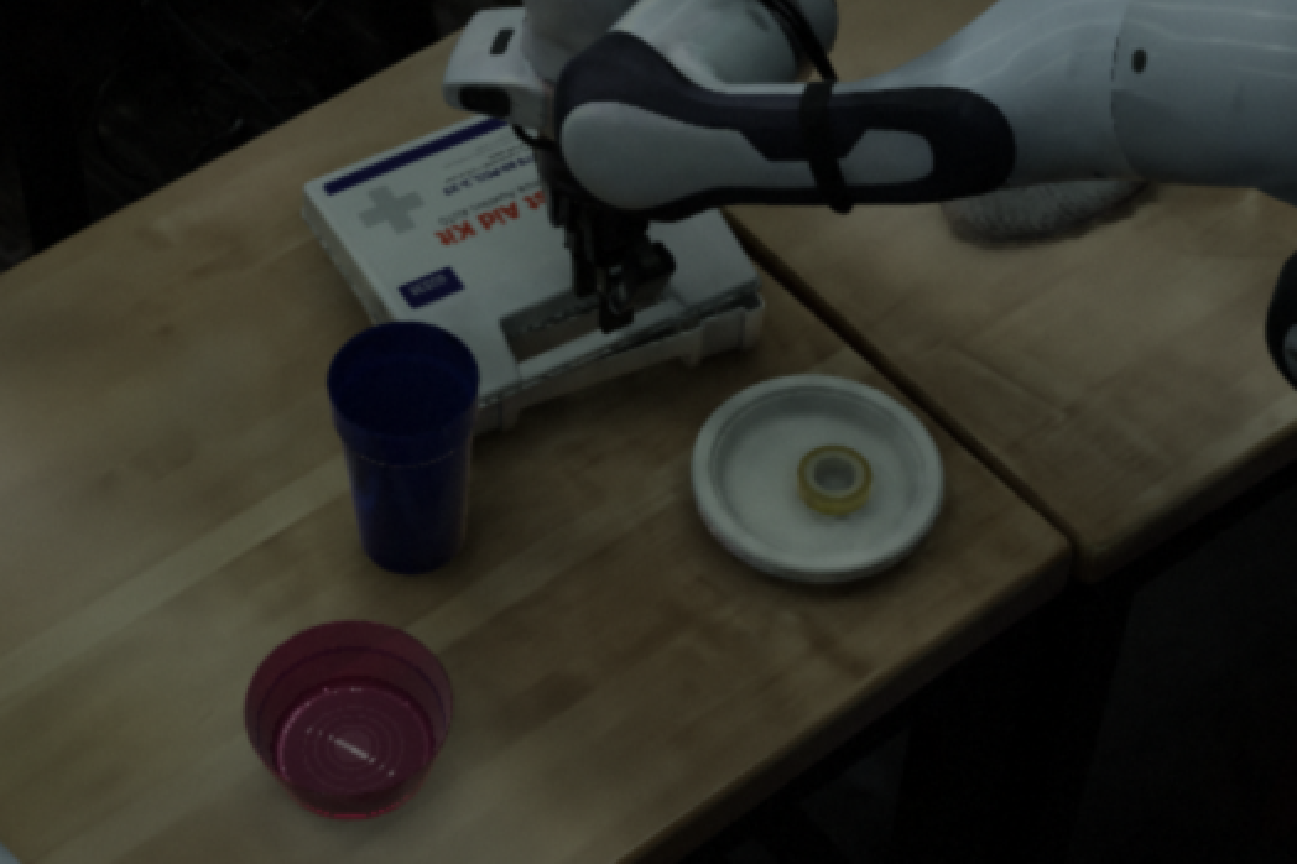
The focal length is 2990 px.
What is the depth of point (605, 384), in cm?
190.6
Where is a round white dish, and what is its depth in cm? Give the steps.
Location: (902, 513)
Edges: (691, 479), (943, 479)
Span in the image = 943 − 691 = 252 px
Actual span ≈ 15.4 cm
Distance from the camera = focal length × actual span ÷ span in the image = 2990 × 15.4 ÷ 252 = 182.7 cm
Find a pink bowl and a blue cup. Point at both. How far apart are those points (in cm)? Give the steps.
Pink bowl: at (365, 746), depth ≈ 173.0 cm
Blue cup: at (417, 451), depth ≈ 170.0 cm
Gap in the image plane ≈ 17.4 cm
Depth gap = 173.0 − 170.0 = 3.0 cm
Total distance = √(gap in the image plane² + depth gap²) = √(17.4² + 3.0²) = 17.7 cm
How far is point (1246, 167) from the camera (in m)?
1.380
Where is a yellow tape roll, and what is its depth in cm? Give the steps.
Location: (818, 461)
Edges: (797, 480), (870, 480)
Span in the image = 870 − 797 = 73 px
Actual span ≈ 4.5 cm
Distance from the camera = focal length × actual span ÷ span in the image = 2990 × 4.5 ÷ 73 = 184.3 cm
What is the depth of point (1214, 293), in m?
1.948
